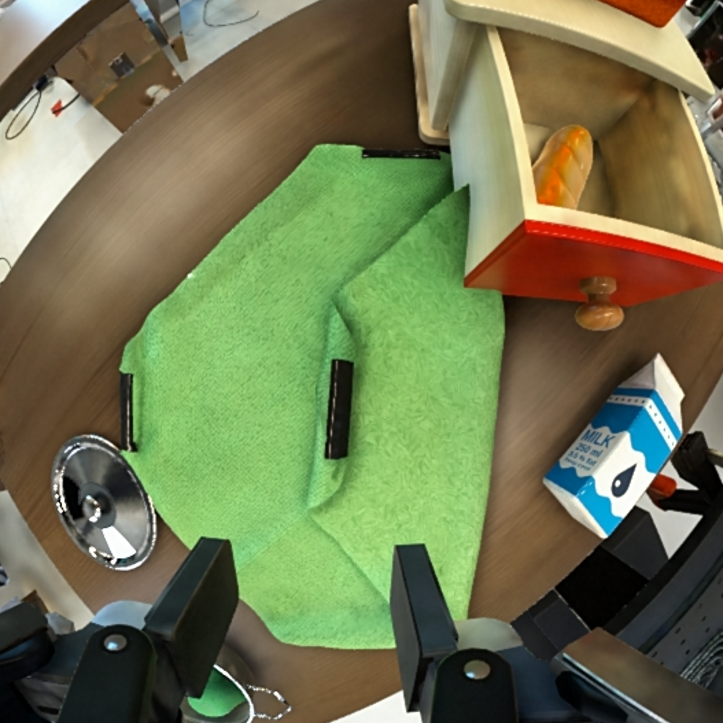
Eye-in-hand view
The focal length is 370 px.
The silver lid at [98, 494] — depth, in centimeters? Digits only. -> 19.2
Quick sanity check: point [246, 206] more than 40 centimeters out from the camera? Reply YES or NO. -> NO.
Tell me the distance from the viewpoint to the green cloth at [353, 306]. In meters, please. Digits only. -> 0.193
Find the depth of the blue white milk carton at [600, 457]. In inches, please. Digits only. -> 6.3
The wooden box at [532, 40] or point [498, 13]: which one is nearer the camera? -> point [498, 13]
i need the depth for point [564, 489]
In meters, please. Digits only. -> 0.167
